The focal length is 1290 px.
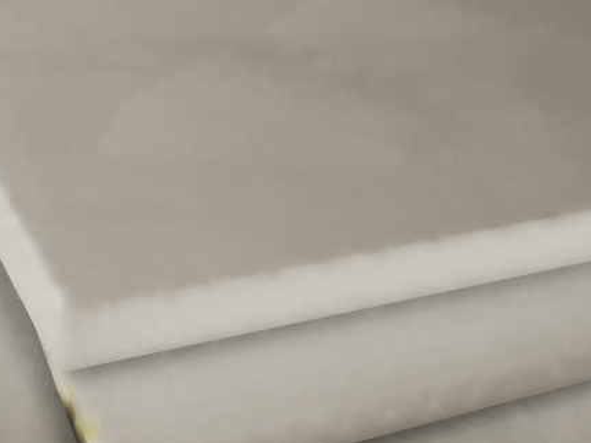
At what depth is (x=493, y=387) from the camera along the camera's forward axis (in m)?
0.224

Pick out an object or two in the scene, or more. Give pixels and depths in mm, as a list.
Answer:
- flat rectangular block [104, 92]: 233 mm

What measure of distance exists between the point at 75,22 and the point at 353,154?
0.197 ft

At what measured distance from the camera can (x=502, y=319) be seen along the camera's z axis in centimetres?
23.4

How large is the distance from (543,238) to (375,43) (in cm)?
5.5

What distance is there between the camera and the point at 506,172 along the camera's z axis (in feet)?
0.783

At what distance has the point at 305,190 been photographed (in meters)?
0.225

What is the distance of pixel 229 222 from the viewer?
216mm

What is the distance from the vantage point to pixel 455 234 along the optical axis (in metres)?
0.224

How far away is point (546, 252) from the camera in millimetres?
240

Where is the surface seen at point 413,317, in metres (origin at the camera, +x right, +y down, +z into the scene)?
(0.021, 0.017, 0.230)

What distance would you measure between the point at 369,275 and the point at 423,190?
0.020 m

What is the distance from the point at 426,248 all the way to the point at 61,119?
0.068 m

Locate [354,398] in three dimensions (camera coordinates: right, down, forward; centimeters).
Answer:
(1.0, 2.9, 21.5)

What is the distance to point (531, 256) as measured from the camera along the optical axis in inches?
9.39
